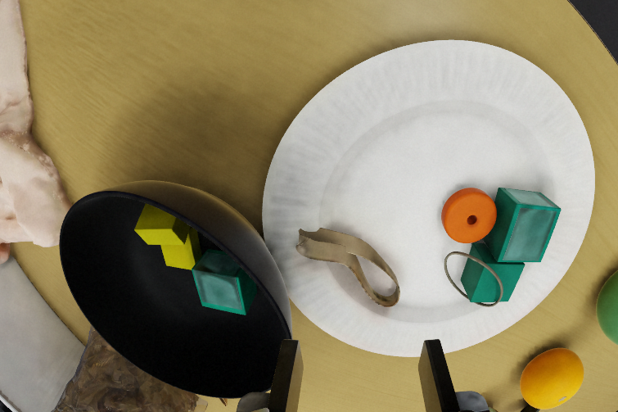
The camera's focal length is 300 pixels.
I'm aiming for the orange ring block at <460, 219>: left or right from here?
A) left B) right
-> B
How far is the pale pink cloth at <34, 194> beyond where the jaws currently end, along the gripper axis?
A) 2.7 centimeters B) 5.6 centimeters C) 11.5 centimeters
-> B
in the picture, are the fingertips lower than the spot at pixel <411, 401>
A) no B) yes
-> A
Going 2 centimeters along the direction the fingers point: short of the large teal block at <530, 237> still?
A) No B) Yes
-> B
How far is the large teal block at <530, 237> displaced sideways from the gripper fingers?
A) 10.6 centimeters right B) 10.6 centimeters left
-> A
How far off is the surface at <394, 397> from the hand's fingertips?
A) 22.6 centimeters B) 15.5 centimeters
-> A
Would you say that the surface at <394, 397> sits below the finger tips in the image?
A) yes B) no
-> A
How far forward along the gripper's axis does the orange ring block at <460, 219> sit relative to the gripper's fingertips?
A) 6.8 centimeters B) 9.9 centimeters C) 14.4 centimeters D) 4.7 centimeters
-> A
